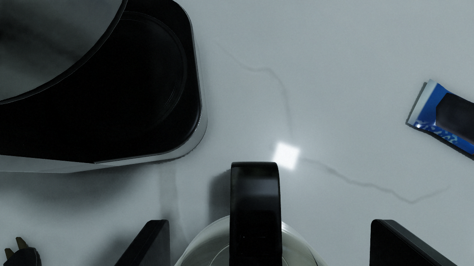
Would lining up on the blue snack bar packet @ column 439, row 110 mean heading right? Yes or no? Yes
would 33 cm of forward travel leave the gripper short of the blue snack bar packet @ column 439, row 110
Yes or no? No
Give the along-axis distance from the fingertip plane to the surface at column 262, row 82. About 16.7 cm
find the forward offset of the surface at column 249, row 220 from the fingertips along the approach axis About 3.8 cm
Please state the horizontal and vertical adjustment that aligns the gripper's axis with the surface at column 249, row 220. Left by 0.5 cm, then down by 1.3 cm
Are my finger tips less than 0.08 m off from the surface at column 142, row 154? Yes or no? No
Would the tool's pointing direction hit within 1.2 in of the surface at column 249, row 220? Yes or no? Yes
